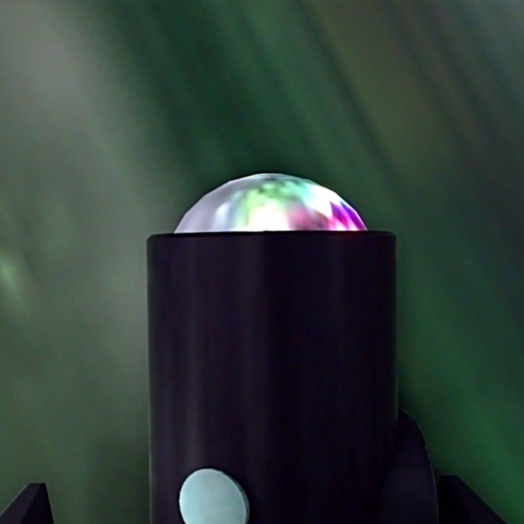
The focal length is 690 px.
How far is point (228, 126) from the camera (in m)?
0.15
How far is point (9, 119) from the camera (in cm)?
15.4
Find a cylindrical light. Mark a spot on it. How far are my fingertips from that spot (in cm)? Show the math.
Where the fingertips would meet: pixel (240, 501), depth ≈ 13.3 cm
Cylindrical light: pixel (256, 389), depth ≈ 10.3 cm
Ahead = object depth - fingertip depth = 10.3 - 13.3 = -3.0 cm
Right of the fingertips ≈ 0.2 cm
Down from the fingertips ≈ -2.6 cm
Total distance = √(ahead² + right² + down²) = √((-3.0)² + 0.2² + (-2.6)²) = 4.0 cm
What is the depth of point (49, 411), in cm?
15.5
